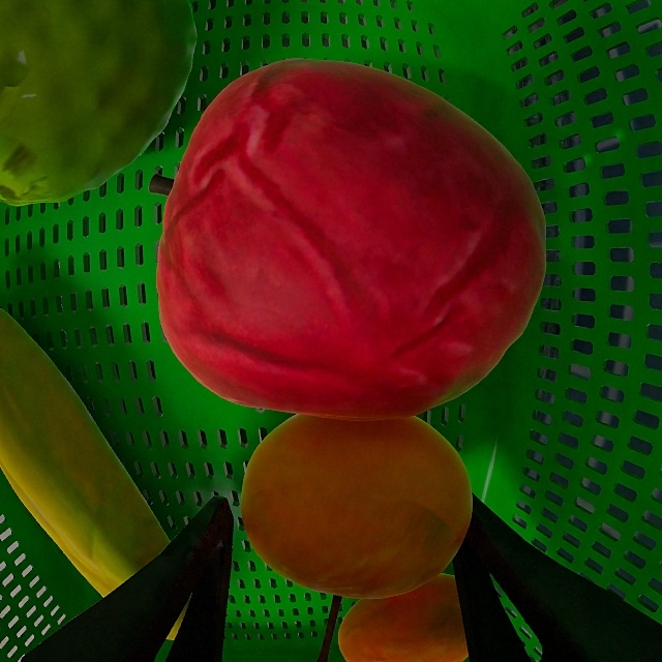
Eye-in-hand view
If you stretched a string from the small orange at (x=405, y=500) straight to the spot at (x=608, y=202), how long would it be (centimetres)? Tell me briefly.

Best guess: 17.5 centimeters.

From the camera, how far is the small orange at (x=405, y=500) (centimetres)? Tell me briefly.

Close to 5.8 centimeters.

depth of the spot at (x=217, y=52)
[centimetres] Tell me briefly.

Around 8.1 centimeters.

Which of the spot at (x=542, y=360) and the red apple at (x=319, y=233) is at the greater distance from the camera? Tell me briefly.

It's the spot at (x=542, y=360).

